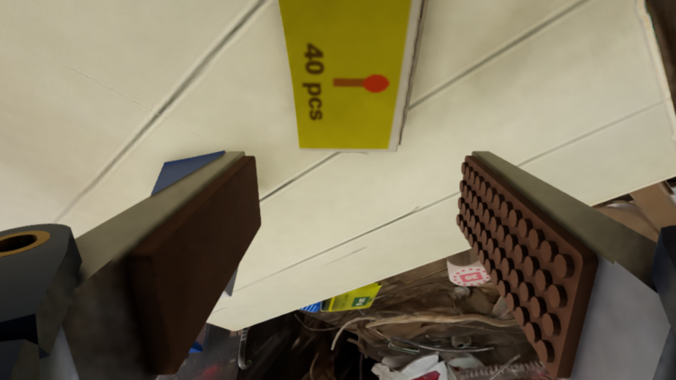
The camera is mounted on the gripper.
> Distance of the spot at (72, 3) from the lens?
Maybe 10.4 centimetres.
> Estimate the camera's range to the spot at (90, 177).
Looks like 16.1 centimetres.
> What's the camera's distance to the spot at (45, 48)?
It's 11.5 centimetres away.
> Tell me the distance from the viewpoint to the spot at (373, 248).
It's roughly 19.8 centimetres from the lens.
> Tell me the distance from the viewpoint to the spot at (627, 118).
Around 12.6 centimetres.
